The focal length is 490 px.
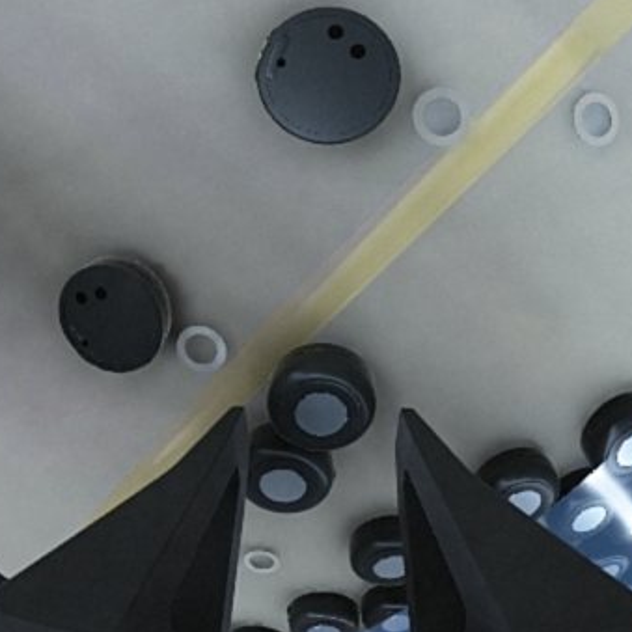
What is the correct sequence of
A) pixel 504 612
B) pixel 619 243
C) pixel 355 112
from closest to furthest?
pixel 504 612 → pixel 355 112 → pixel 619 243

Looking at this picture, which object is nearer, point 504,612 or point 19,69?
point 504,612

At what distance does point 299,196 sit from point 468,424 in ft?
0.272

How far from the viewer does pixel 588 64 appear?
0.318 feet

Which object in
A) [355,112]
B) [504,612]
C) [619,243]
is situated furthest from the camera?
[619,243]

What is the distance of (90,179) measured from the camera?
0.372 ft

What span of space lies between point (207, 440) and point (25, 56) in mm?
108

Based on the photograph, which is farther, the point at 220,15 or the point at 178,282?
the point at 178,282

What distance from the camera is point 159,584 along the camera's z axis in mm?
56

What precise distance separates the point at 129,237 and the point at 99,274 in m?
0.014

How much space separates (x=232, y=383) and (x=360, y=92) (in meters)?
0.084

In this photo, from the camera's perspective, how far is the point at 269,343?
0.130 m

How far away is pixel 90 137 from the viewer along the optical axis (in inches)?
4.28

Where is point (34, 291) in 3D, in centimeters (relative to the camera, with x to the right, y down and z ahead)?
(-8.2, -0.7, 12.6)

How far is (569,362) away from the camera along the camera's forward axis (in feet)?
0.428

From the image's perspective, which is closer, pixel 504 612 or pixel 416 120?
pixel 504 612

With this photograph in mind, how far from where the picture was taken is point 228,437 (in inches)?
3.75

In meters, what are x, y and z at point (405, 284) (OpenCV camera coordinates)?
(0.023, -0.008, 0.122)

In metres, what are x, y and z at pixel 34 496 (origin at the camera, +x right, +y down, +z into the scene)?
(-0.111, 0.071, 0.161)

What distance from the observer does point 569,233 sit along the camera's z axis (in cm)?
11.5

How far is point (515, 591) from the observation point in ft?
0.160

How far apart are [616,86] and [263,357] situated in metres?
0.119

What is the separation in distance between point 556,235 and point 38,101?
0.460ft
